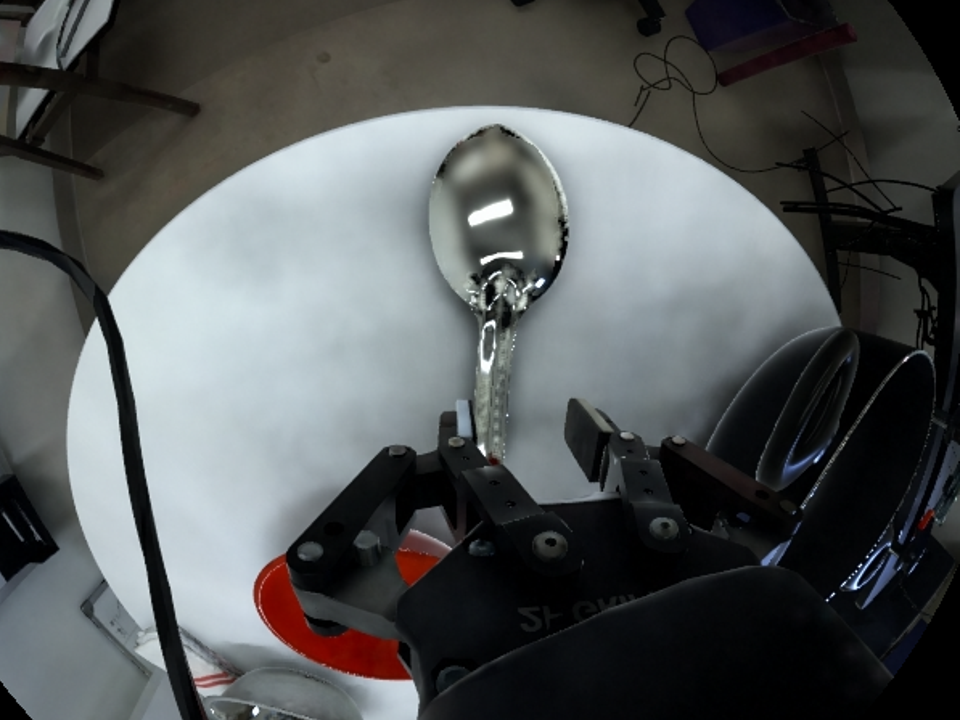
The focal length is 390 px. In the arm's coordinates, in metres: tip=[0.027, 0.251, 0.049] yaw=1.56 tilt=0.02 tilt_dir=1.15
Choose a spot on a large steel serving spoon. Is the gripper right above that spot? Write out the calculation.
Large steel serving spoon: at (515, 193)
Going straight down, the gripper lands at: (505, 389)
Offset right in the image ~ -0.002 m
Offset up in the image ~ 0.099 m
Image right, in the arm's axes = (cos(yaw), sin(yaw)) = (cos(1.56), sin(1.56)) = (0.011, 1.000)
Image up, in the arm's axes = (-sin(yaw), cos(yaw)) = (-1.000, 0.011)
Move = offset right * image right + offset up * image up = -0.002 * (0.011, 1.000) + 0.099 * (-1.000, 0.011) = (-0.099, -0.001) m
Target = tip + move = (0.027, 0.251) + (-0.099, -0.001) = (-0.072, 0.250) m
Length of the move = sqrt((-0.099)**2 + (-0.001)**2) = 0.099 m
Lined up (within 0.02 m)? 0.099 >= 0.02, so no
